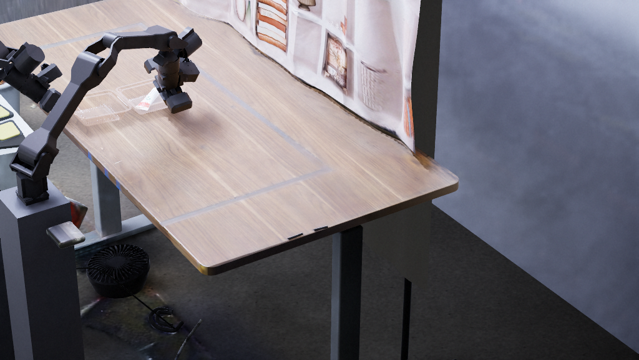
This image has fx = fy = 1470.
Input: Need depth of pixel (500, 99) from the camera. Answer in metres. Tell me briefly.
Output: Looks like 4.79 m.
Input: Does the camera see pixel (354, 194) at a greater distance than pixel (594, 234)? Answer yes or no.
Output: No.
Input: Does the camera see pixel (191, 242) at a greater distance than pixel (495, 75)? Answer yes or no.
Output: No.
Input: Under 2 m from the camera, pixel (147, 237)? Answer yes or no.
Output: No.
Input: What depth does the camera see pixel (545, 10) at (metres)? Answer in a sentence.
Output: That's 4.49 m.
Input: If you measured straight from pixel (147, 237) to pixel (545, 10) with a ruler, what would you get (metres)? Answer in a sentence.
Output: It's about 1.58 m.
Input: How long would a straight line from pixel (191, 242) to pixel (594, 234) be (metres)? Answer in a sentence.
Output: I get 1.59 m.
